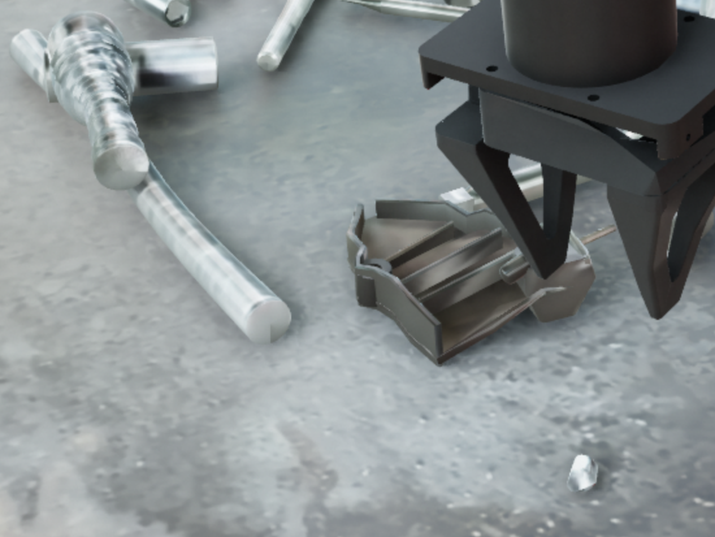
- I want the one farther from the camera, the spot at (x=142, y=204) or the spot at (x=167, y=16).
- The spot at (x=167, y=16)
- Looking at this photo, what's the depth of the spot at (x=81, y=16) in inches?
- 43 in
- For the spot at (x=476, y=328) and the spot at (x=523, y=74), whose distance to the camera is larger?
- The spot at (x=476, y=328)
